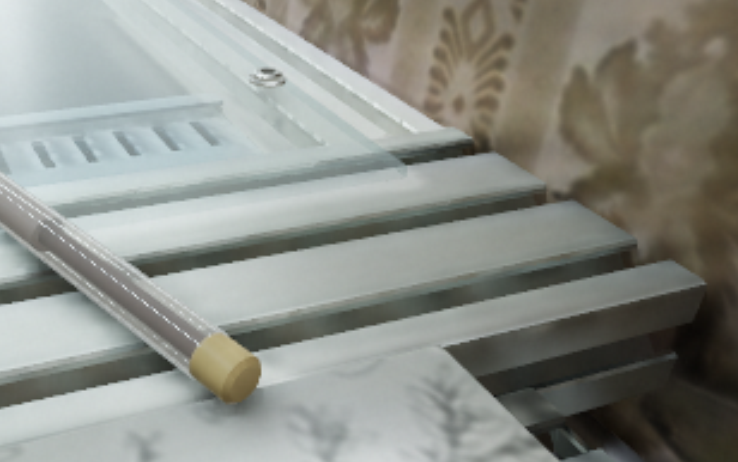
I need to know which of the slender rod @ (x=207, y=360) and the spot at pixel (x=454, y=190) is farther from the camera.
The spot at pixel (x=454, y=190)
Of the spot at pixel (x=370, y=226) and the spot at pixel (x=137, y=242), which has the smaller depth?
The spot at pixel (x=137, y=242)
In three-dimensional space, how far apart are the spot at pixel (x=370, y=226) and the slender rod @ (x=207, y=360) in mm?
86 mm
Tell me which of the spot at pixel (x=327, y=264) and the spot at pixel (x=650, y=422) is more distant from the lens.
The spot at pixel (x=650, y=422)
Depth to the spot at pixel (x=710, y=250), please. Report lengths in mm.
203 mm
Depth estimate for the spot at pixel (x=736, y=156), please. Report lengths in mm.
195 mm
